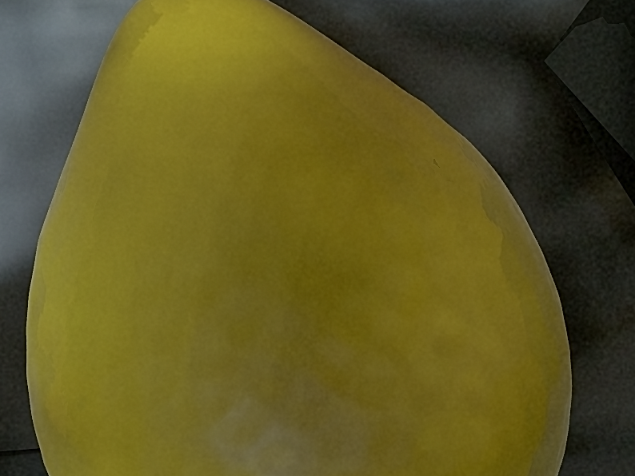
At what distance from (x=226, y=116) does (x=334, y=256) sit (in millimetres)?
17

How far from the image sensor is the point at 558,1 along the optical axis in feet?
0.432

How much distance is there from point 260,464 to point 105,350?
18 millimetres

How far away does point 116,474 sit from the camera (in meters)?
0.094

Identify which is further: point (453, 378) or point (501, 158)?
point (501, 158)

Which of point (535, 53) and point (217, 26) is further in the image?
point (535, 53)

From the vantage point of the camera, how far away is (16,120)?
5.32 inches

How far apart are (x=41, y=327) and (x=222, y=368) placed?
2.2 centimetres

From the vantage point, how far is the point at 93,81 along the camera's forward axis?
135 millimetres

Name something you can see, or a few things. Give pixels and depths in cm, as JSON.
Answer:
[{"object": "yellow lemon", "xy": [344, 433], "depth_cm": 8.9}]

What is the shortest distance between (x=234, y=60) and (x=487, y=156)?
2.21 inches

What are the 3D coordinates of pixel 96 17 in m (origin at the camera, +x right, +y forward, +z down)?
(-0.029, 0.133, -0.029)

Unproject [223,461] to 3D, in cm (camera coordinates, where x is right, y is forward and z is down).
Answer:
(-0.8, 9.0, 2.0)

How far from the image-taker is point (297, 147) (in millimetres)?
94

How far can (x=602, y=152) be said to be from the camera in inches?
4.37

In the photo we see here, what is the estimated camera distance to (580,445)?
0.156 meters

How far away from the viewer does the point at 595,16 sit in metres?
0.106

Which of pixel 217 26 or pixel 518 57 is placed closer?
pixel 217 26
